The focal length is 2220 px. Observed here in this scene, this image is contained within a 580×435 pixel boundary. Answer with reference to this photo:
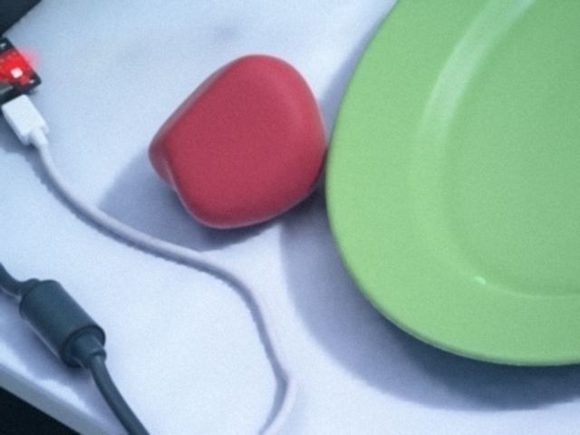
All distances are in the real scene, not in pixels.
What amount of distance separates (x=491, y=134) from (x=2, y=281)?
0.526 ft

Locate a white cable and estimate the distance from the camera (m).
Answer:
(37, 127), 0.742 m

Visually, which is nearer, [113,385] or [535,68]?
[113,385]

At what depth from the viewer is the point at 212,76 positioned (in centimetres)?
69.2

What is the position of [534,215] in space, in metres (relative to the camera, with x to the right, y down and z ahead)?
(0.073, -0.001, 0.667)

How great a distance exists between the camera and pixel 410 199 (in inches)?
26.30

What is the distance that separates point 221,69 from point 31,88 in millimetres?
101

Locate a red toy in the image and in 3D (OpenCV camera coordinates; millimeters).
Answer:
[247,165], at (-13, -16, 676)

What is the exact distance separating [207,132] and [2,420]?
471 millimetres

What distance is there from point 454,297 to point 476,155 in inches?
2.71

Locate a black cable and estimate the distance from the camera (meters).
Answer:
[48,295], 0.675 meters

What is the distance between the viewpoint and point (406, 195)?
2.196ft

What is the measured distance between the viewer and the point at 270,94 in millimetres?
674

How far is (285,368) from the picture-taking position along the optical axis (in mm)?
650

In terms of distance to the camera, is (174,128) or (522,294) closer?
(522,294)

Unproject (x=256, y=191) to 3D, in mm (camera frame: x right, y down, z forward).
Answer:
(-10, -8, 677)

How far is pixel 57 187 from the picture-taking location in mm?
727

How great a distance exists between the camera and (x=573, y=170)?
676mm

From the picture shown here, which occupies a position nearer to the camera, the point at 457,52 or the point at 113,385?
the point at 113,385

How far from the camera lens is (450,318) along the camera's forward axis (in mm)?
628
